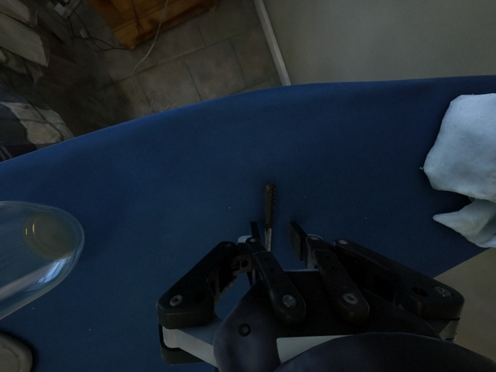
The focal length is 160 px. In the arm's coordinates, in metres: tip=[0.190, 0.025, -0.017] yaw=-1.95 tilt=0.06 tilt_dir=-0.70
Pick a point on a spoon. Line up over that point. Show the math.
Spoon: pixel (269, 191)
Spot straight below the gripper: (271, 227)
Offset right in the image ≈ -0.003 m
Offset up in the image ≈ 0.040 m
Image right, in the arm's axes = (cos(yaw), sin(yaw)) = (cos(-1.95), sin(-1.95)) = (-0.370, -0.929)
Image up, in the arm's axes = (-sin(yaw), cos(yaw)) = (0.929, -0.370)
Move = offset right × image right + offset up × image up = -0.003 × (-0.370, -0.929) + 0.040 × (0.929, -0.370) = (0.038, -0.012) m
New position = tip + move = (0.190, 0.025) + (0.038, -0.012) = (0.228, 0.013) m
Length of the move = √(0.038² + (-0.012)²) = 0.040 m
Lined up to begin with (within 0.02 m)? 0.040 ≥ 0.02, so no
